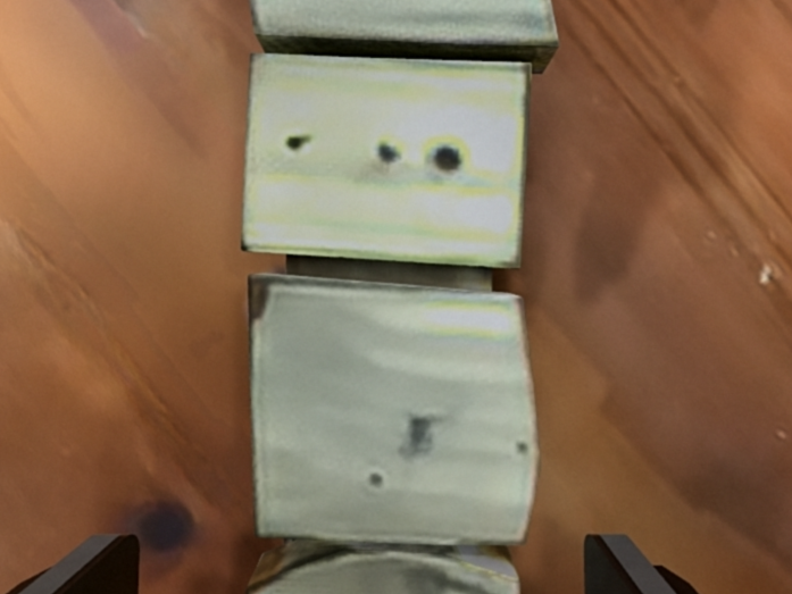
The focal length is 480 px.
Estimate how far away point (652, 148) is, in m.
0.161
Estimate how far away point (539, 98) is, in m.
0.162
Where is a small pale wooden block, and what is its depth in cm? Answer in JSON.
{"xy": [318, 124], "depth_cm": 11.0}
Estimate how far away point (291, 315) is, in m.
0.107
